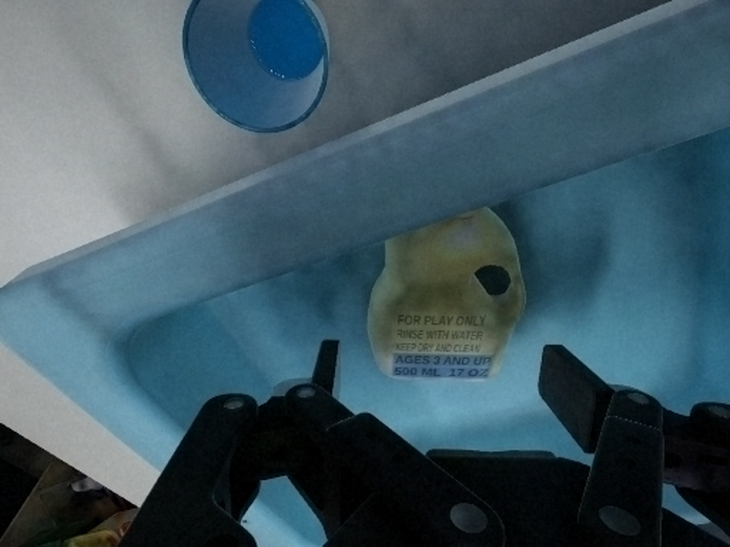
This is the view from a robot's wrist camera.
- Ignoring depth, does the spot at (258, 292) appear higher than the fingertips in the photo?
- Yes
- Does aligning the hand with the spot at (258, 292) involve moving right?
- No
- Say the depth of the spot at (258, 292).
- 18.4 centimetres
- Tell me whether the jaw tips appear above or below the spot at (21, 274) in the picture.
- Below
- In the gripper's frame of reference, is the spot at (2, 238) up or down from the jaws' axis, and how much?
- Up: 3.8 centimetres
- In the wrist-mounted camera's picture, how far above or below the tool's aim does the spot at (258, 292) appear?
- Up: 2.0 centimetres
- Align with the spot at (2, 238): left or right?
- Left
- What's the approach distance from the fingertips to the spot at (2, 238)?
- 5.7 centimetres
